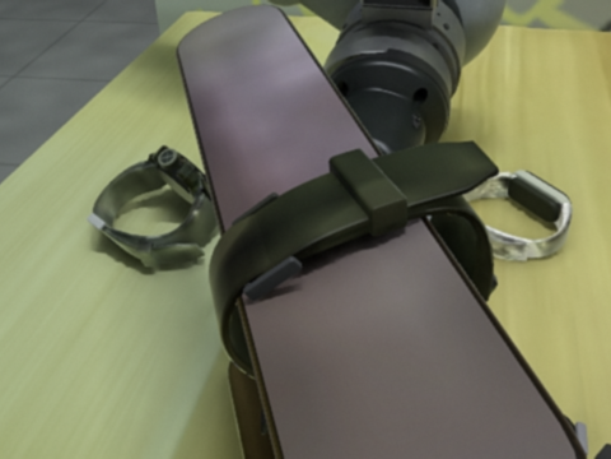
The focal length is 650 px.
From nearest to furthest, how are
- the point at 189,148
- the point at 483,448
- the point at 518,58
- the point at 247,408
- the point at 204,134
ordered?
the point at 483,448
the point at 204,134
the point at 247,408
the point at 189,148
the point at 518,58

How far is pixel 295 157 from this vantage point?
0.182 m

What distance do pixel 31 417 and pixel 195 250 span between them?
0.124 m

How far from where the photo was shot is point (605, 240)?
0.389 meters

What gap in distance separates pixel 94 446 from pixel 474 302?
212 millimetres

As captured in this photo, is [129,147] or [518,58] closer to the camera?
[129,147]

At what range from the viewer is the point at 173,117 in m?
0.523

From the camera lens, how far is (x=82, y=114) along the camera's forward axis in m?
0.532

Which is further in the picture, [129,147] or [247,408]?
[129,147]

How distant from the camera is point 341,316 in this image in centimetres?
13.4

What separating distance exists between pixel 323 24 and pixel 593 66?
0.861 feet

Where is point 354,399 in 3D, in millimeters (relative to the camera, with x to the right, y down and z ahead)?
(9, 31, 119)

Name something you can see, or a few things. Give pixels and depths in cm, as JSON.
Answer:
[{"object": "white fitness band", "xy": [514, 184], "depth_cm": 41.1}, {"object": "watch", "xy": [177, 172], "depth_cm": 38.4}]

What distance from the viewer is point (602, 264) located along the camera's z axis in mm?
372

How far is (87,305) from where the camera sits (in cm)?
35.0

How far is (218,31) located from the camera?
266 millimetres

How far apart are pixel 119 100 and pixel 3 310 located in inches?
10.04

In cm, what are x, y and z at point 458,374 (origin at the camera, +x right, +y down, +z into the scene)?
(2.7, 2.6, 11.7)
